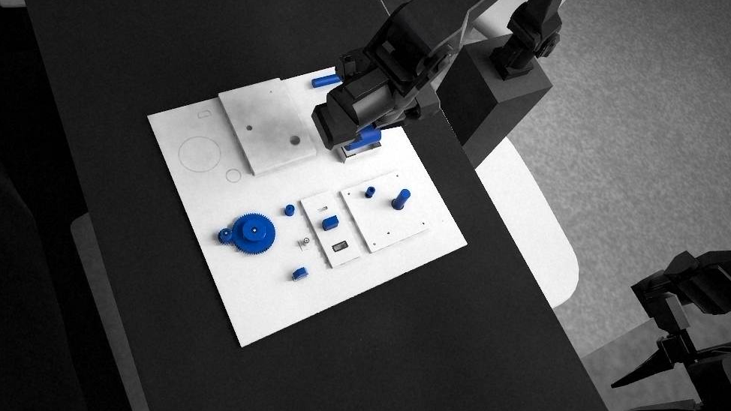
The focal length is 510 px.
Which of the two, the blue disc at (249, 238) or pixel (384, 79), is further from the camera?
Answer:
The blue disc at (249, 238)
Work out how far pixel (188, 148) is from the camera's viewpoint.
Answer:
Roughly 0.775 metres
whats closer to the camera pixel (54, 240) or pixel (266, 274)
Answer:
Pixel (266, 274)
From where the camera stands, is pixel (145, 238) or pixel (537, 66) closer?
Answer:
Pixel (145, 238)
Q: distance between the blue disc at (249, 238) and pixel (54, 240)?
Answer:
Roughly 1.069 metres
